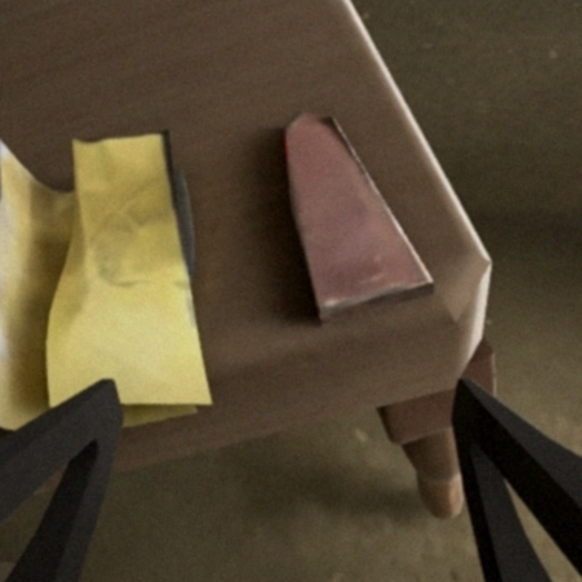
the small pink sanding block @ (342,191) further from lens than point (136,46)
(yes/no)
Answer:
no
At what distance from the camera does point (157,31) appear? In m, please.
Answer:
around 0.304 meters
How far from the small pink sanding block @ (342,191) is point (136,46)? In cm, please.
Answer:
around 19.2 centimeters
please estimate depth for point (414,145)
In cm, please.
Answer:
around 20.3 centimeters
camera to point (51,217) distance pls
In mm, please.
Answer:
around 224 millimeters
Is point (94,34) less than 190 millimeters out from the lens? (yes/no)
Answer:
no
